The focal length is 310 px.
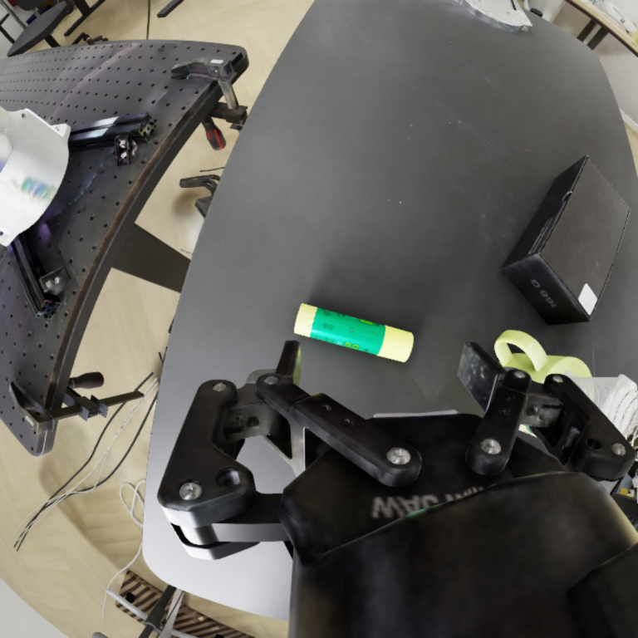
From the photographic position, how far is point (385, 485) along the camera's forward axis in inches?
2.63

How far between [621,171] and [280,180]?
2.009ft

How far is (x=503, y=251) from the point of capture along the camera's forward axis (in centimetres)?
32.7

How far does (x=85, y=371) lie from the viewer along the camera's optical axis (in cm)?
105.4

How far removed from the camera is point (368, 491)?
0.065m

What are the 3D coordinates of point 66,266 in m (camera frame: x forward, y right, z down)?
(0.301, -0.318, -0.066)

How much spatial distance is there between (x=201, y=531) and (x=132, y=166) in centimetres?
40.2

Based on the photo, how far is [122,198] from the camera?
30.6cm

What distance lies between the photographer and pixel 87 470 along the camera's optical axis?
1022 millimetres

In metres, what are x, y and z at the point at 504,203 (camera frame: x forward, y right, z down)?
(0.331, 0.235, -0.147)

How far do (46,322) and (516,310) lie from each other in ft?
1.913

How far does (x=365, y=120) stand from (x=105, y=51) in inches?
20.55

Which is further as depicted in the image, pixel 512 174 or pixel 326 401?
pixel 512 174

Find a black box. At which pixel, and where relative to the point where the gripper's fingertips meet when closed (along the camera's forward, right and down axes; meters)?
(572, 234), offset (0.081, 0.238, -0.106)

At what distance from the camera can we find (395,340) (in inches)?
11.44

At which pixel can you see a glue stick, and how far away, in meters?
[309, 326], 0.293 meters

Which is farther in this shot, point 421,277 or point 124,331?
point 124,331

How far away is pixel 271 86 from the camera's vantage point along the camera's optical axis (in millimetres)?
346
